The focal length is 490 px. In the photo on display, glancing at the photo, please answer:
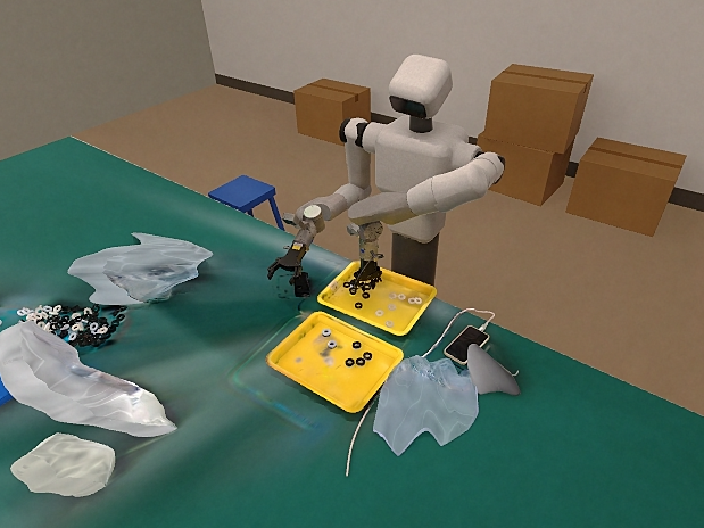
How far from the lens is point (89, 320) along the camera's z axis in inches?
61.86

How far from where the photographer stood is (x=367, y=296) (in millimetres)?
1648

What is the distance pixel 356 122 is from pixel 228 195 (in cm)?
138.9

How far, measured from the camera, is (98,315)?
1.62 m

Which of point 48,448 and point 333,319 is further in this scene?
point 333,319

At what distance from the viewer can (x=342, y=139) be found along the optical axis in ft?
5.44

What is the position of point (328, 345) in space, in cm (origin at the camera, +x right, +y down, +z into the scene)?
(-7.1, 24.5, 147.5)

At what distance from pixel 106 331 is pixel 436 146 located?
1.17 m

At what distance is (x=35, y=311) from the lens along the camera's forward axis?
1.63 meters

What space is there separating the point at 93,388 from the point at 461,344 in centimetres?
101.0

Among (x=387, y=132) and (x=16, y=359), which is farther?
(x=387, y=132)

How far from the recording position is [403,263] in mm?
1767

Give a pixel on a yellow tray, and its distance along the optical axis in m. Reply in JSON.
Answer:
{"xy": [346, 304], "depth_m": 1.631}

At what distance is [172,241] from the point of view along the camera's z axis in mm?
1774

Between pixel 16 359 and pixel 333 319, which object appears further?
pixel 333 319

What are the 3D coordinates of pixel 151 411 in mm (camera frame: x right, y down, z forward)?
(-518, 381, 1264)

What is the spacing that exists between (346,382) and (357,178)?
0.78 m

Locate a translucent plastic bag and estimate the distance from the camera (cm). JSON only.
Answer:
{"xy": [437, 406], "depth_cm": 128.5}

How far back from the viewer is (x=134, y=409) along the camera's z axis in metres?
1.24
